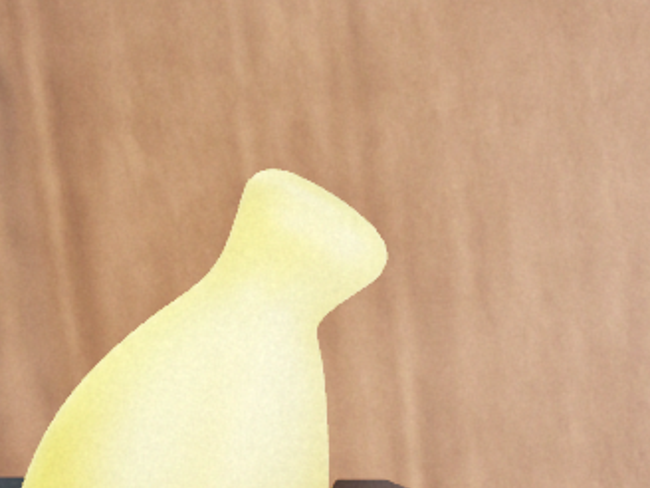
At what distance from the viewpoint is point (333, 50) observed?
0.559 feet

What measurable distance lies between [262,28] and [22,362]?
0.04m

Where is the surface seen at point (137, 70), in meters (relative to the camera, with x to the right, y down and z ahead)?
(-0.018, -0.017, 0.171)

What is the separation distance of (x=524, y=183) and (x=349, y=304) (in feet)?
0.07

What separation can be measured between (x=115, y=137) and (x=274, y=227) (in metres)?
0.05

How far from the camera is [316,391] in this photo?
13.0 cm

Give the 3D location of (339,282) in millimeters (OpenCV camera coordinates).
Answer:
(1, 3, 126)

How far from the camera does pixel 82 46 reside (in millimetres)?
170

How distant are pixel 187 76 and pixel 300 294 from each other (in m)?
0.05

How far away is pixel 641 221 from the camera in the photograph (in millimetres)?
177

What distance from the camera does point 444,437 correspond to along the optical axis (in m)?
0.18

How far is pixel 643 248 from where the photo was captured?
0.18 metres

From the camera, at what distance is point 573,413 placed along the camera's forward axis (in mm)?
183

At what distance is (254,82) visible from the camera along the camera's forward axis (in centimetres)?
17.1

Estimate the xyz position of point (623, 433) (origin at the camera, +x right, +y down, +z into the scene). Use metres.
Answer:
(0.031, 0.020, 0.184)

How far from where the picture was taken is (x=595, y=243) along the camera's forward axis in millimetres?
177
